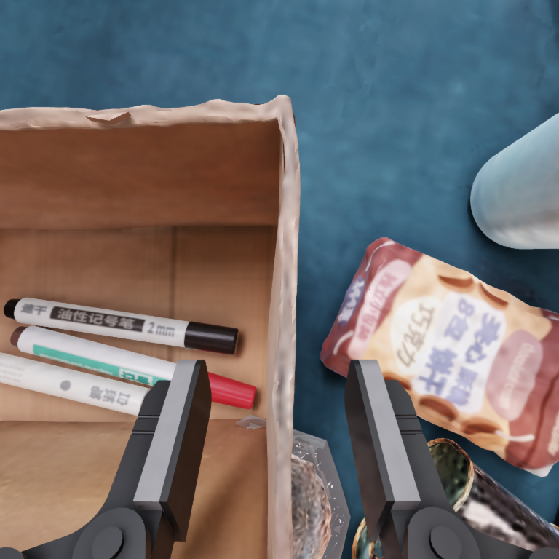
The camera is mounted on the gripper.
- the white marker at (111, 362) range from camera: 0.210 metres
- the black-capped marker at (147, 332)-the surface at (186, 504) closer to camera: the surface at (186, 504)
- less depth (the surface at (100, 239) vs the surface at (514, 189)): the surface at (514, 189)
